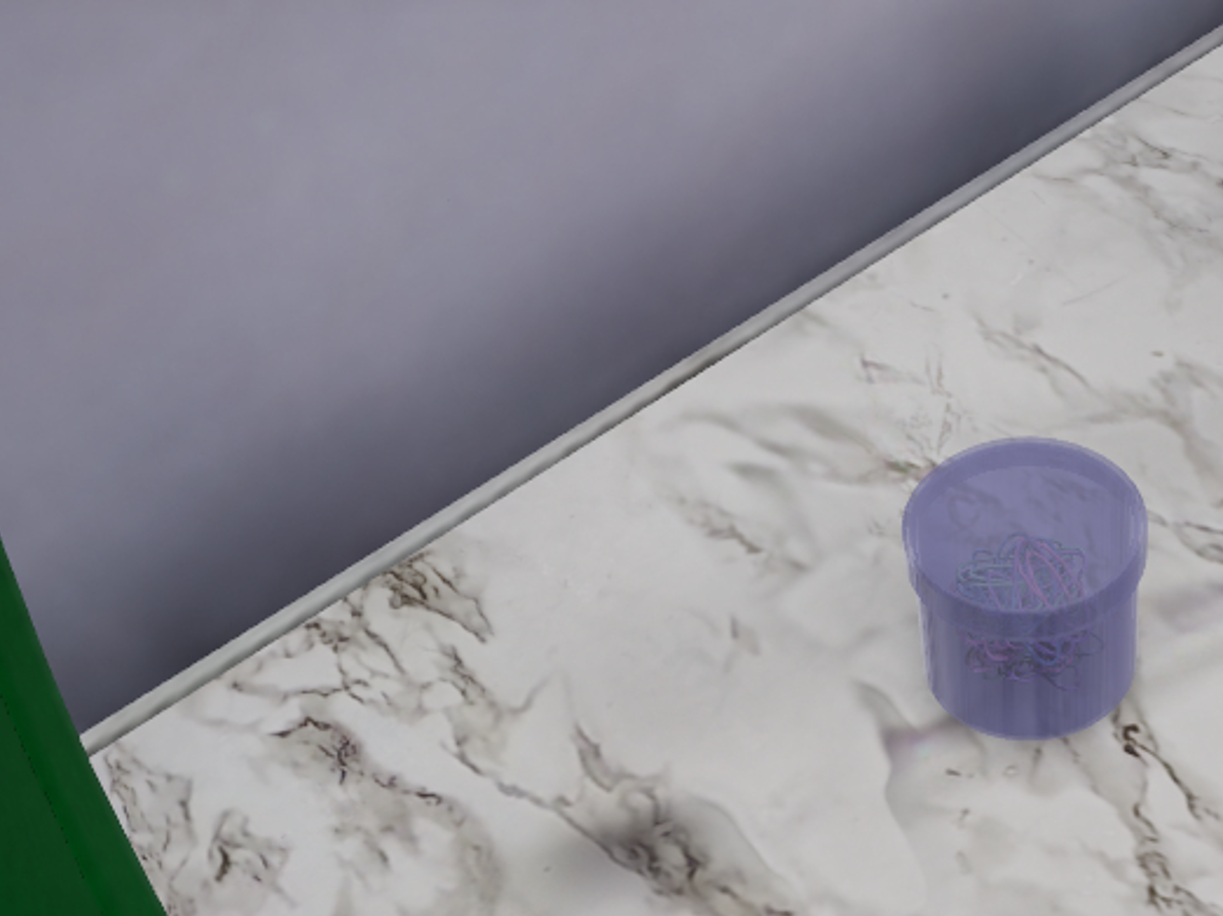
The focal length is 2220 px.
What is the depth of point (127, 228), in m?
0.55
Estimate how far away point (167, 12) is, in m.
0.53
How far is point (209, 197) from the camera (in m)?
0.56
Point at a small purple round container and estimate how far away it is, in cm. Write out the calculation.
Location: (1008, 671)
Endpoints: (923, 670), (1136, 661)
Apparent span = sqrt((1136 - 923)**2 + (670 - 661)**2) = 213 px
Real span ~ 5.1 cm
Distance from the camera = focal length * real span / apparent span = 2220 * 5.1 / 213 = 53.2 cm
